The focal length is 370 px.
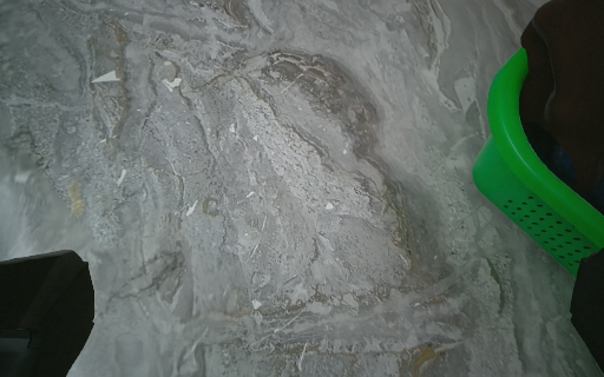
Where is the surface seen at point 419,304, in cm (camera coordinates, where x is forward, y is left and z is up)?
(26.1, -8.2, -8.1)

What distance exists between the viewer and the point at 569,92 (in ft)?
0.609

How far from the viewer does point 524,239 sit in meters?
0.286

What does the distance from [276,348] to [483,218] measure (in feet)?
0.594

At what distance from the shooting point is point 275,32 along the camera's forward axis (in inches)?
12.51

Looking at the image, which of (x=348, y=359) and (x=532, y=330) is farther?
(x=532, y=330)

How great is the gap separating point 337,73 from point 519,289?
21.7 cm

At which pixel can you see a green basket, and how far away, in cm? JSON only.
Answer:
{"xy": [527, 177], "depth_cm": 19.3}

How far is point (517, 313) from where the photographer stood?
0.267 meters

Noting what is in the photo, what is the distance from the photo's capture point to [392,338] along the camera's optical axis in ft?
0.828

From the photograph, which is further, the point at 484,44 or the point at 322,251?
the point at 484,44

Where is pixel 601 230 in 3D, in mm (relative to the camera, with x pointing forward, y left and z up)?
(184, -148, -21)

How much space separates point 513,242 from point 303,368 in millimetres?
182

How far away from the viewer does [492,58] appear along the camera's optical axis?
336 millimetres

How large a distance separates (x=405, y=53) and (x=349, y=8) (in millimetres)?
65

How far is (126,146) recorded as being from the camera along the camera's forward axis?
10.71 inches

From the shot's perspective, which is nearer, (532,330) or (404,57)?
(532,330)

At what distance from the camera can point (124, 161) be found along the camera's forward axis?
26.8 centimetres
